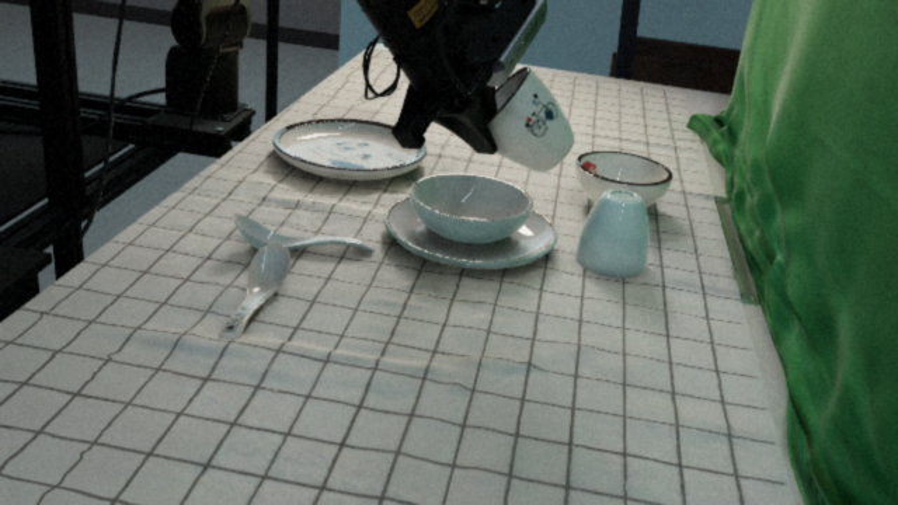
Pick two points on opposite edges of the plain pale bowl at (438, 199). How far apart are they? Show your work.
Real span ≈ 12.1 cm
Opposite edges: (412, 209), (532, 209)
Apparent span = 532 - 412 = 120 px
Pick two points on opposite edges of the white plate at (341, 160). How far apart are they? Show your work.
Real span ≈ 18.5 cm
Opposite edges: (275, 148), (426, 148)
Apparent span = 426 - 275 = 151 px
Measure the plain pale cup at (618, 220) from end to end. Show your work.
Real span ≈ 9.0 cm
Opposite edges: (607, 276), (625, 189)
Apparent span = √((625 - 607)² + (276 - 189)²) = 89 px
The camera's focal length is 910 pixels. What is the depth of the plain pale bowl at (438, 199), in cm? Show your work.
Distance from the camera = focal length · real span / apparent span = 910 · 12.1 / 120 = 91.8 cm
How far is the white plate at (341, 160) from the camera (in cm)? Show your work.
Distance from the camera = focal length · real span / apparent span = 910 · 18.5 / 151 = 111.5 cm
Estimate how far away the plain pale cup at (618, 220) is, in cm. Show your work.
Distance from the camera = focal length · real span / apparent span = 910 · 9.0 / 89 = 92.0 cm
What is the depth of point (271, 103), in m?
1.892
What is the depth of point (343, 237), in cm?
90.1
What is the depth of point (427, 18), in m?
0.680
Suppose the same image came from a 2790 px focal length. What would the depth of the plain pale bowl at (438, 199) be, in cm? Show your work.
Distance from the camera = focal length · real span / apparent span = 2790 · 12.1 / 120 = 281.3 cm
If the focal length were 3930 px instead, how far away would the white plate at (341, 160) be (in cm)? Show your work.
Distance from the camera = focal length · real span / apparent span = 3930 · 18.5 / 151 = 481.5 cm
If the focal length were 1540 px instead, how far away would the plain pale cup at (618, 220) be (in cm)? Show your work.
Distance from the camera = focal length · real span / apparent span = 1540 · 9.0 / 89 = 155.7 cm
